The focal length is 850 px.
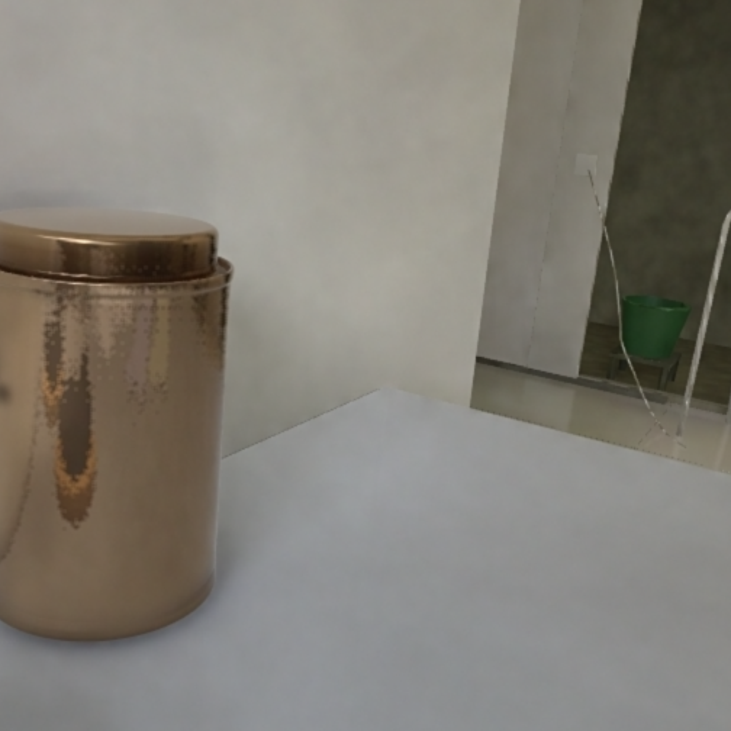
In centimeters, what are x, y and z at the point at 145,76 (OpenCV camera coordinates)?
(-9.4, -12.4, 36.0)

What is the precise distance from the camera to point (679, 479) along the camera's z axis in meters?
0.495

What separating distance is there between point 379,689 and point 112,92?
25.4cm

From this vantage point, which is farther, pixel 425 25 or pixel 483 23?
pixel 483 23

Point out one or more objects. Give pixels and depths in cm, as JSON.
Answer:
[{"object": "copper metal canister", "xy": [116, 434], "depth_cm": 27.0}]

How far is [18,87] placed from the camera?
0.307 meters

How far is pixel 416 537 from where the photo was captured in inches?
15.42

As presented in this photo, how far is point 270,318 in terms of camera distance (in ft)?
1.567

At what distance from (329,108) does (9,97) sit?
0.719ft

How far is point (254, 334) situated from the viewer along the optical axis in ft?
1.533

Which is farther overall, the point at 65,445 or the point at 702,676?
the point at 702,676

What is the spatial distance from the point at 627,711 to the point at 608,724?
0.037ft

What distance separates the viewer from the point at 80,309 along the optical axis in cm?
25.6

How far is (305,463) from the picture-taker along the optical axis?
46.4 centimetres

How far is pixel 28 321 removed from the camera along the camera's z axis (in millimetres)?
259

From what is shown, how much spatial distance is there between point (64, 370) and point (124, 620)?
9.3 centimetres

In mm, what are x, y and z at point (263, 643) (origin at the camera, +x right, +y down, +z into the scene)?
(-37, 100, 300)

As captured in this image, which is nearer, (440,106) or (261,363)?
(261,363)
